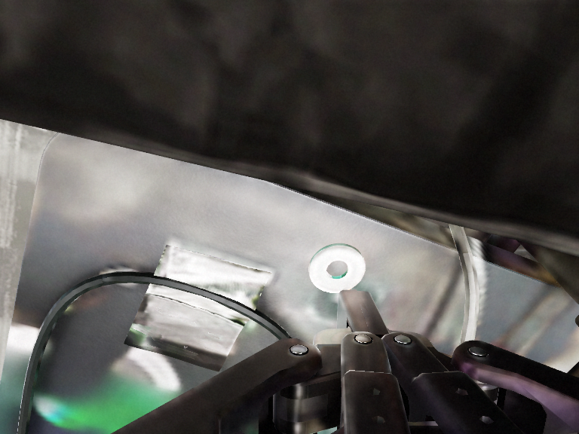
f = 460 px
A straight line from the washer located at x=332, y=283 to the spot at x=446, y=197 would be 10cm long.
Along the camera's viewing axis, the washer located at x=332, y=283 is 17cm out.
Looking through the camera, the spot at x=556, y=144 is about 7cm away.
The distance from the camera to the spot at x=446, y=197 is 7cm.
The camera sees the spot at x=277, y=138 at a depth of 6cm.
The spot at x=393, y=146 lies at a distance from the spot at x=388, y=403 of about 5cm.
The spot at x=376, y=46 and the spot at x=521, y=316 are 16cm apart.
